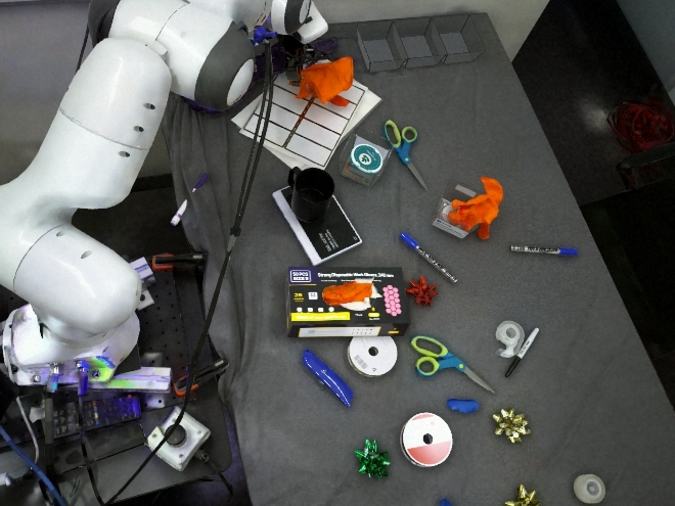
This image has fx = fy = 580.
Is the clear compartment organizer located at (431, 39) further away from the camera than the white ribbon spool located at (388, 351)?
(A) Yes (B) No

A

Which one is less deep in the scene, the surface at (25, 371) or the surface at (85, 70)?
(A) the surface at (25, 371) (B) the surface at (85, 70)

B

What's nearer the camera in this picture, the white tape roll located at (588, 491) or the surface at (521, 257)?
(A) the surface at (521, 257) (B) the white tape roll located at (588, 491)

B

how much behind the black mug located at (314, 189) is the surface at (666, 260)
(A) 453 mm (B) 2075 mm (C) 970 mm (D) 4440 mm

A

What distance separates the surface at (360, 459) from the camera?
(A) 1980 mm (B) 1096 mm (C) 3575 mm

B

